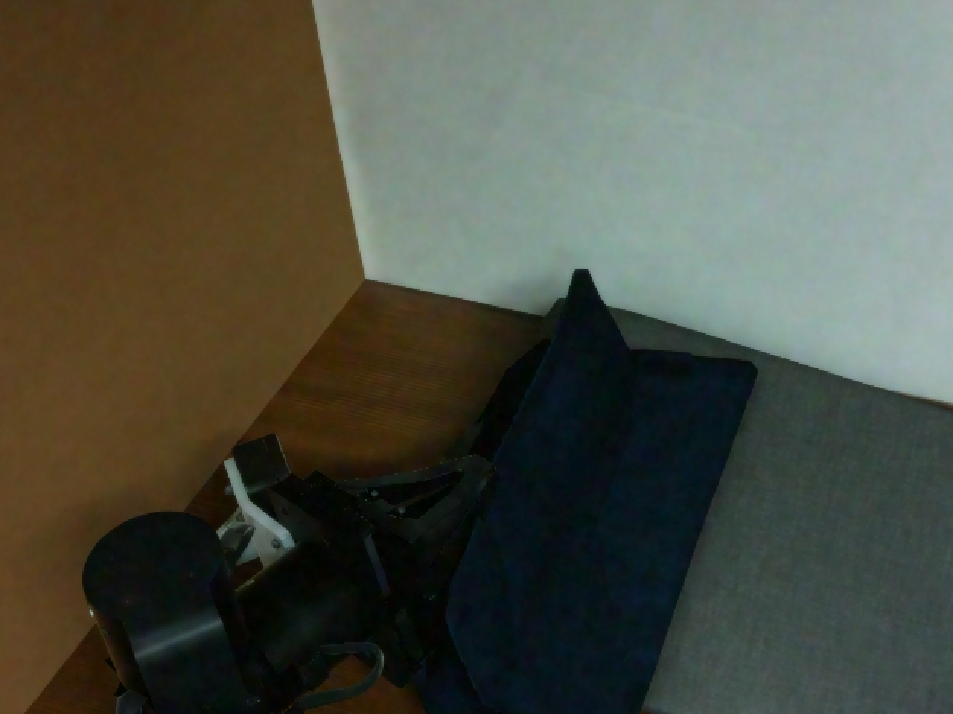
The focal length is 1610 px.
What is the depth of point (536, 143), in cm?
91.8
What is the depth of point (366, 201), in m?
1.01
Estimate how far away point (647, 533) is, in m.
0.83
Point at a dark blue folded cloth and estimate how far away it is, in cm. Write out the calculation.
Pixel: (560, 487)
Opposite edges: (482, 487), (690, 559)
Apparent size = √((690 − 482)² + (559 − 487)²) = 220 px
Actual size ≈ 11.5 cm
Distance = focal length × actual size / apparent size = 1610 × 11.5 / 220 = 84.2 cm
